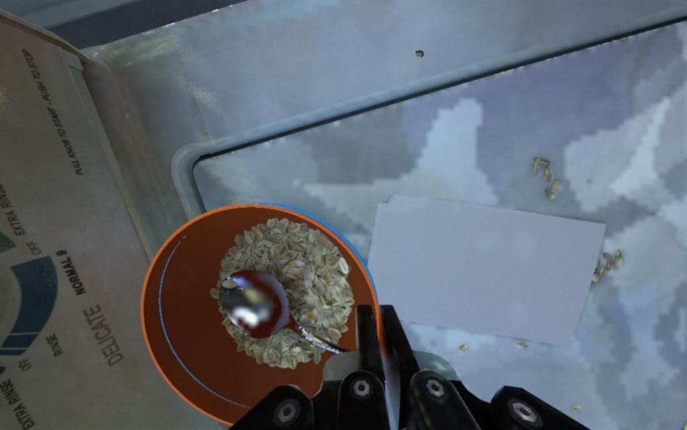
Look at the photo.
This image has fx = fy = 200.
**Tell me how much farther the gripper must advance to line up with the white sheet seen at column 547, row 296. [mm]**
roughly 54 millimetres

**Tell me how much farther the gripper must advance to line up with the rolled oats seen at column 295, row 230. [mm]**
roughly 40 millimetres

**Tell me how much farther the gripper must advance to line up with the metal spoon seen at column 270, row 308. [mm]**
roughly 33 millimetres

